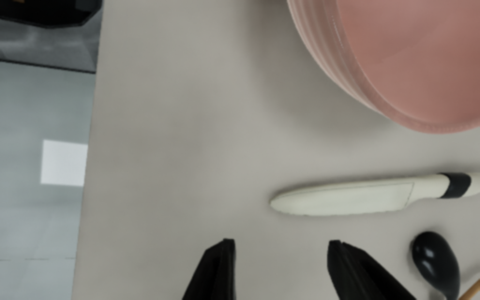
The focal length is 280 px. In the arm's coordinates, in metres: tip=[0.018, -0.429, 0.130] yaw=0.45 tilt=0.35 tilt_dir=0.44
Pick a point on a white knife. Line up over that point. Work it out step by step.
White knife: pixel (335, 200)
Going straight down, the gripper lands at: (207, 151)
Error right in the picture: about 0.086 m
Error up in the picture: about -0.045 m
Picture right, in the arm's axes = (cos(yaw), sin(yaw)) = (cos(0.45), sin(0.45)) = (0.900, 0.435)
Picture up, in the arm's axes = (-sin(yaw), cos(yaw)) = (-0.435, 0.900)
Move = error right * picture right + error up * picture up = 0.086 * (0.900, 0.435) + (-0.045) * (-0.435, 0.900) = (0.097, -0.003) m
Target = tip + move = (0.018, -0.429) + (0.097, -0.003) = (0.115, -0.432) m
Distance to move = sqrt(0.097^2 + (-0.003)^2) = 0.097 m
Lined up already (within 0.02 m)? 0.097 >= 0.02, so no
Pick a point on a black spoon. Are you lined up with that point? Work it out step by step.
Black spoon: pixel (426, 245)
Going straight down, the gripper lands at: (207, 151)
Error right in the picture: about 0.188 m
Error up in the picture: about -0.109 m
Picture right, in the arm's axes = (cos(yaw), sin(yaw)) = (cos(0.45), sin(0.45)) = (0.900, 0.435)
Picture up, in the arm's axes = (-sin(yaw), cos(yaw)) = (-0.435, 0.900)
Move = error right * picture right + error up * picture up = 0.188 * (0.900, 0.435) + (-0.109) * (-0.435, 0.900) = (0.217, -0.016) m
Target = tip + move = (0.018, -0.429) + (0.217, -0.016) = (0.235, -0.445) m
Distance to move = sqrt(0.217^2 + (-0.016)^2) = 0.218 m
Lined up (within 0.02 m)? 0.218 >= 0.02, so no
